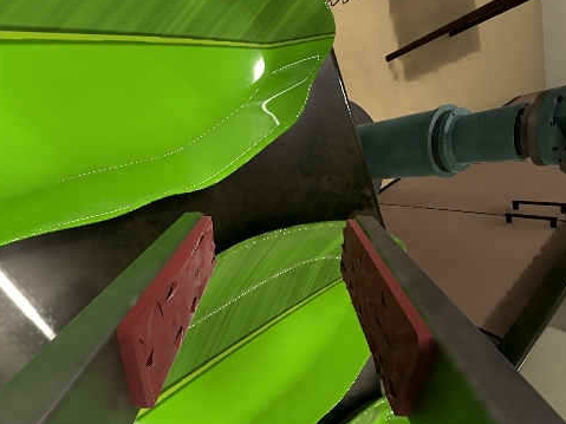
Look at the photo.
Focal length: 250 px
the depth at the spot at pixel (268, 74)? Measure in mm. 151 millimetres.
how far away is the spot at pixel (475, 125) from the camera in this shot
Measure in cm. 48.1 centimetres.
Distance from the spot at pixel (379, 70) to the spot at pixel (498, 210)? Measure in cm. 92.2 centimetres.
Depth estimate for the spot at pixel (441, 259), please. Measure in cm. 74.2 centimetres.
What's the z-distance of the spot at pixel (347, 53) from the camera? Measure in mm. 1233 millimetres.
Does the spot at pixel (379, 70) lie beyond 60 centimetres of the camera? Yes.
